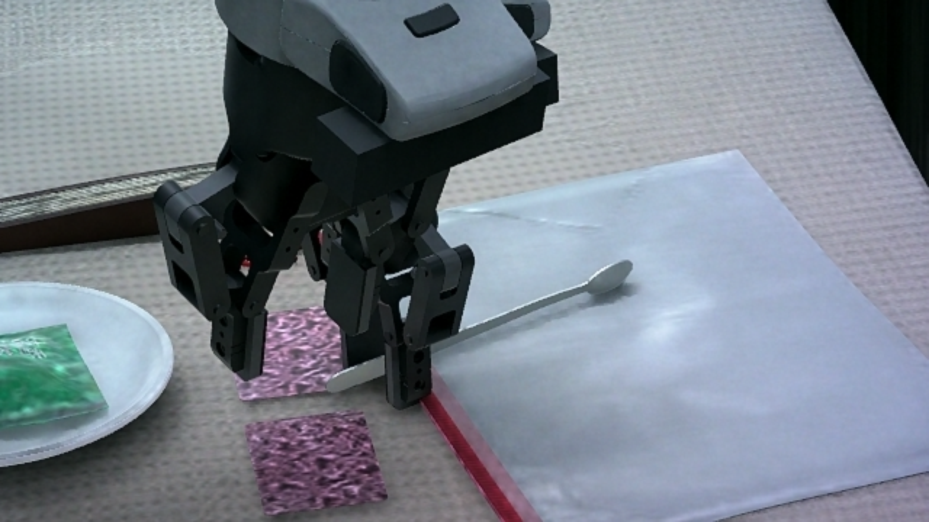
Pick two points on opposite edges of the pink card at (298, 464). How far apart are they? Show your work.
Real size ≈ 5.8 cm
Edges: (254, 470), (375, 454)
Size in the image = √((375 - 254)² + (470 - 454)²) = 122 px
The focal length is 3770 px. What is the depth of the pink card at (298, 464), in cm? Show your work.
Distance = focal length × real size / size in the image = 3770 × 5.8 / 122 = 179.2 cm
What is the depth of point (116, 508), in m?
1.77
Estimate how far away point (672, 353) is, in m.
1.86
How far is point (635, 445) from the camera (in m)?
1.79
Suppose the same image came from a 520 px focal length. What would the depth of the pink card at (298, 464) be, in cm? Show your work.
Distance = focal length × real size / size in the image = 520 × 5.8 / 122 = 24.7 cm
